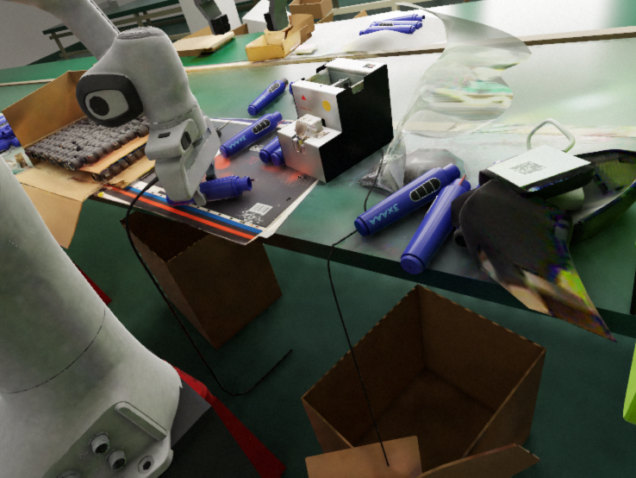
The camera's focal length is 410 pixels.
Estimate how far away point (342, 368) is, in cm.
90.8
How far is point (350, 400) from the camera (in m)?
0.981
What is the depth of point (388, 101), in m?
0.736
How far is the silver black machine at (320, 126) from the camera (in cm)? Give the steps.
True size ≈ 22.2 cm
Endpoints: (281, 150), (389, 84)
Size in pixels = √((389 - 281)² + (150 - 84)²) = 127 px
Distance from the camera = focal length · true size / size in pixels = 410 · 22.2 / 127 = 71.7 cm
